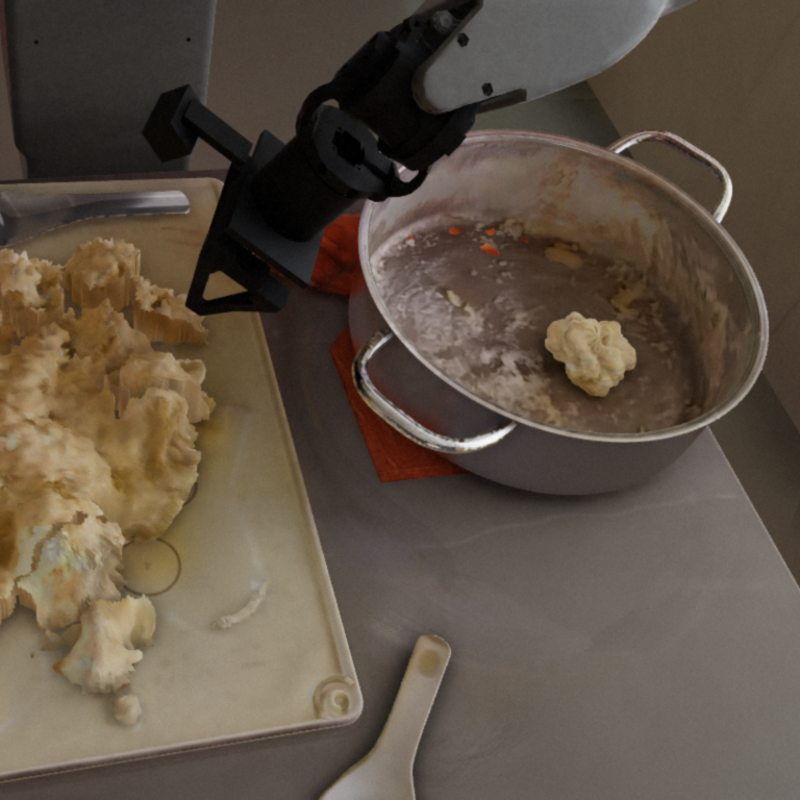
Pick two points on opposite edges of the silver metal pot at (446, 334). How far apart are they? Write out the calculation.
Physical size ≈ 32.1 cm
Opposite edges: (349, 311), (766, 311)
Size in the image = 766 − 349 = 417 px
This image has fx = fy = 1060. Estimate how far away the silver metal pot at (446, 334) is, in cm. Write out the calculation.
Depth = focal length × physical size / size in the image = 1060 × 32.1 / 417 = 81.6 cm
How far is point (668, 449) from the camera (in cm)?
76.6
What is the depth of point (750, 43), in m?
2.191
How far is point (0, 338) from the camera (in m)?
0.775
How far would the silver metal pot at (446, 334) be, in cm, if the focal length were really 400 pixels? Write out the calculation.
Depth = focal length × physical size / size in the image = 400 × 32.1 / 417 = 30.8 cm
